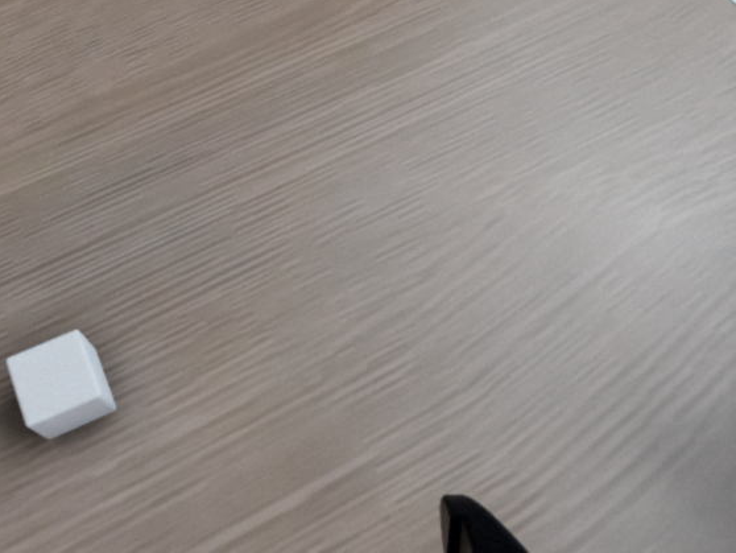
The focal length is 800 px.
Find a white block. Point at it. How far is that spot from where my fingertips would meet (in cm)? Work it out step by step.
Where the fingertips would meet: at (348, 499), depth ≈ 14.0 cm
White block: at (63, 391), depth ≈ 20.5 cm
Forward = object depth − fingertip depth = 20.5 − 14.0 = 6.5 cm
Right of the fingertips ≈ -7.0 cm
Down from the fingertips ≈ -0.7 cm
Total distance = √(forward² + right² + down²) = √(6.5² + (-7.0)² + (-0.7)²) = 9.6 cm
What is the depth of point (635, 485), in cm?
21.5
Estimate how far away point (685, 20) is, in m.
0.279
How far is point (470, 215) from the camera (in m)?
0.247
